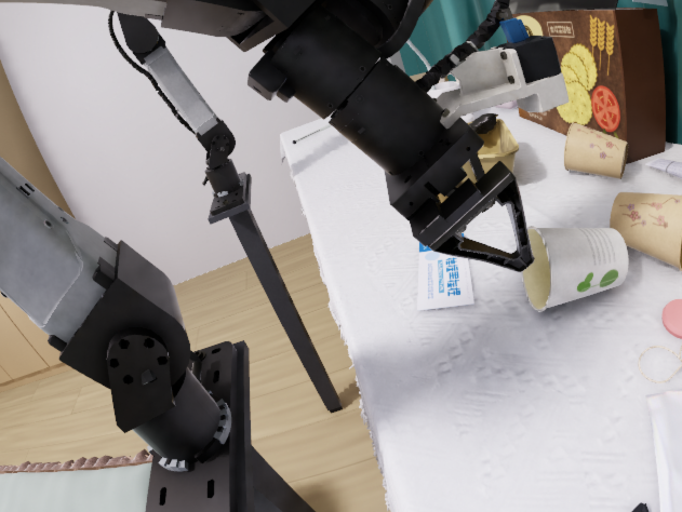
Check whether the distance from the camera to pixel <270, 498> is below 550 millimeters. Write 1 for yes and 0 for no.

1

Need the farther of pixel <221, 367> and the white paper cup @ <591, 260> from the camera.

pixel <221, 367>

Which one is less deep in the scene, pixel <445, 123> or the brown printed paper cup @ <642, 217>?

pixel <445, 123>

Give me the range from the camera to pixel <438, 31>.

1171 millimeters

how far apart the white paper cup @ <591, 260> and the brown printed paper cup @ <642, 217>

91 millimeters

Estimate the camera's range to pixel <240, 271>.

2121 millimeters

